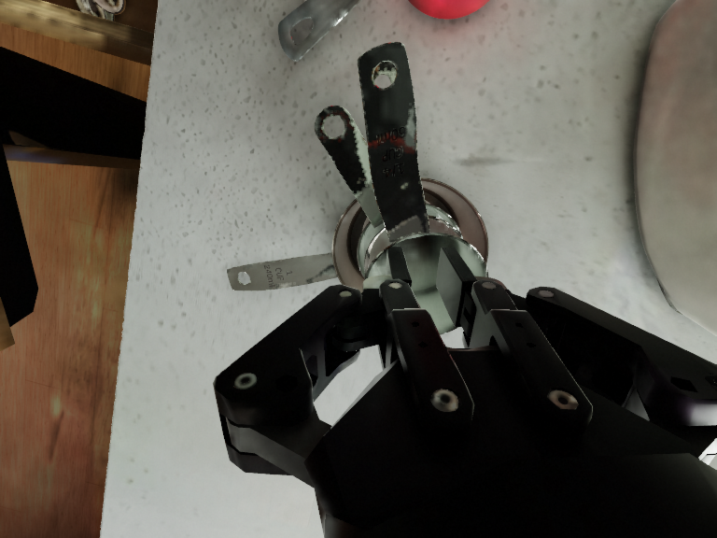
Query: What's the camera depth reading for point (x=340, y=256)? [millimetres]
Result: The camera is 217 millimetres from point (x=340, y=256).
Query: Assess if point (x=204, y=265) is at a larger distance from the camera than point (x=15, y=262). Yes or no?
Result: No
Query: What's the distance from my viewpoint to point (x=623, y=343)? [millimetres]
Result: Maybe 100 millimetres.
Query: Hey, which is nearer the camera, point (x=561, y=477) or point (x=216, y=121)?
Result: Should be point (x=561, y=477).
